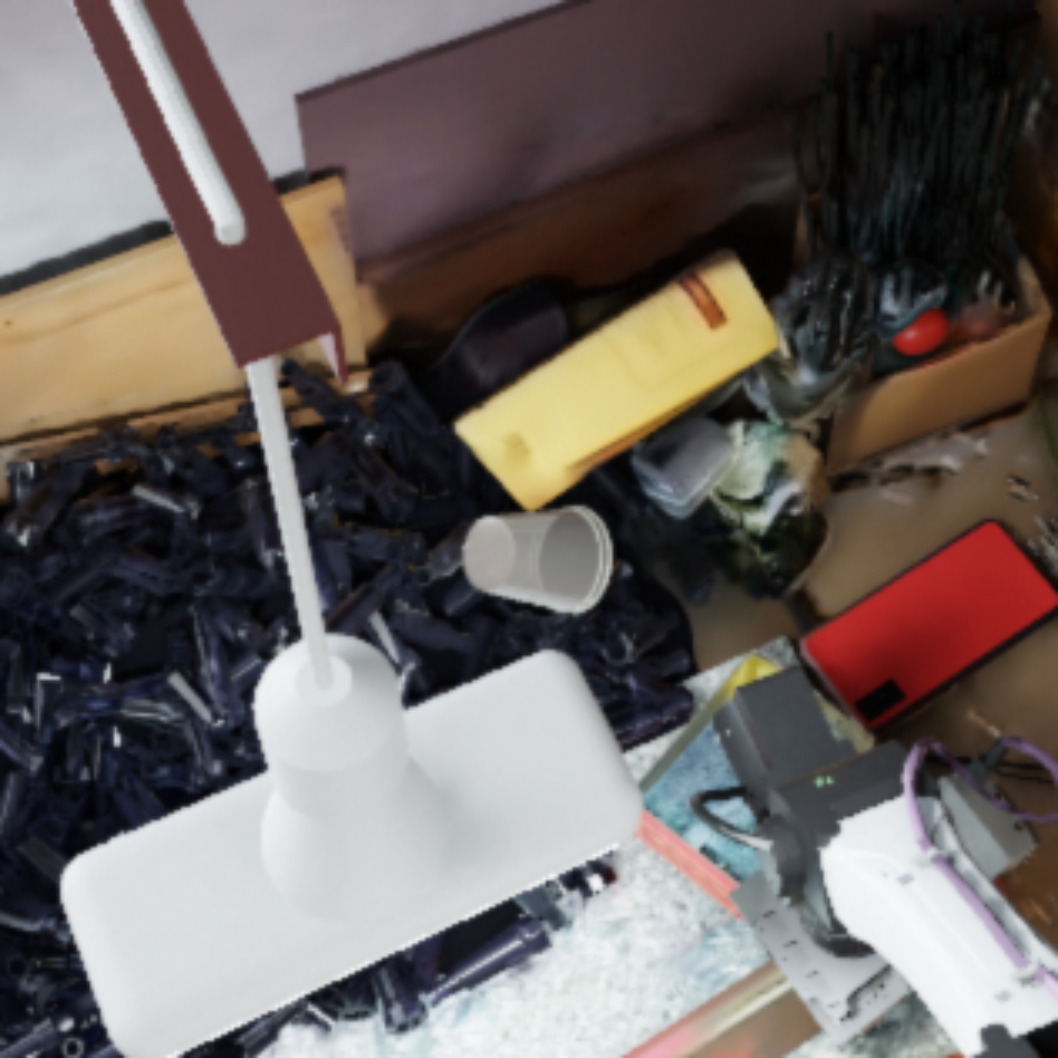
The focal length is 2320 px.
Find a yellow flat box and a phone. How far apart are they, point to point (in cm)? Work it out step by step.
Yellow flat box: at (634, 346), depth ≈ 146.0 cm
Phone: at (898, 634), depth ≈ 149.4 cm
Gap in the image plane ≈ 25.2 cm
Depth gap = 149.4 − 146.0 = 3.4 cm
Total distance = √(gap in the image plane² + depth gap²) = √(25.2² + 3.4²) = 25.4 cm
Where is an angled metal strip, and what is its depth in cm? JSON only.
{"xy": [741, 1046], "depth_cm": 130.9}
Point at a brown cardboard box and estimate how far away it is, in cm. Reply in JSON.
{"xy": [919, 413], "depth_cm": 155.7}
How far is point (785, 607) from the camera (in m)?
1.514
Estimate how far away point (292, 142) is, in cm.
132.6
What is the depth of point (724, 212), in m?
1.566
